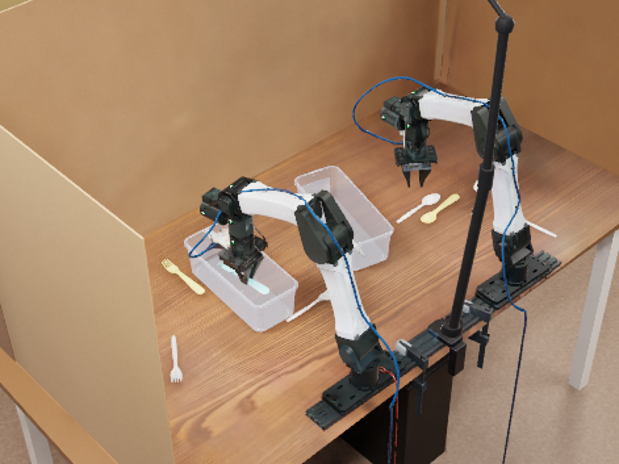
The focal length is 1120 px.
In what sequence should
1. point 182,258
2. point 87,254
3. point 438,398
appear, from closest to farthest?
point 87,254 < point 182,258 < point 438,398

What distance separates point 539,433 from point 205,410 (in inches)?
50.84

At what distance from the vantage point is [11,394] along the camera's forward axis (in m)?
2.506

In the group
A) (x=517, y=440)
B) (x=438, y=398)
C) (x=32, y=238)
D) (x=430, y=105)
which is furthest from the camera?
(x=517, y=440)

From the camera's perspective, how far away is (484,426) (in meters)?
3.371

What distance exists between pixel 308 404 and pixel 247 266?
1.103 ft

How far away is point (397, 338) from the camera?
103.47 inches

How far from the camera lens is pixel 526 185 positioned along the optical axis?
3.061 metres

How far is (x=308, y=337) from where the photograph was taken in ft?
8.639

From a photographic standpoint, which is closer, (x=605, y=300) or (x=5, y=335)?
(x=5, y=335)

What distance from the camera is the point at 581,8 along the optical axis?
291.6 cm

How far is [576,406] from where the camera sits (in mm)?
3427

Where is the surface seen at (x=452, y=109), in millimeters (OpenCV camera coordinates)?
(331, -283, 2594)

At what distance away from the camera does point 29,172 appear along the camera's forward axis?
1.960 m

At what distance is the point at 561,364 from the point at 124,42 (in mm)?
1806

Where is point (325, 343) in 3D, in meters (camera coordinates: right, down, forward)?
(0.037, 0.262, 2.617)

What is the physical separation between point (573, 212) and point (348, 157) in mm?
639

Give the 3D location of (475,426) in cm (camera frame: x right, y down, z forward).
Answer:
(49.8, 58.5, 337.1)

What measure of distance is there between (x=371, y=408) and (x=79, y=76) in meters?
0.987

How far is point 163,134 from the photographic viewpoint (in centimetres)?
277.5

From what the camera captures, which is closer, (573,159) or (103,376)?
(103,376)

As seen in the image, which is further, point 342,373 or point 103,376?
point 342,373

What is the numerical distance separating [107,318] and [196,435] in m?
0.510
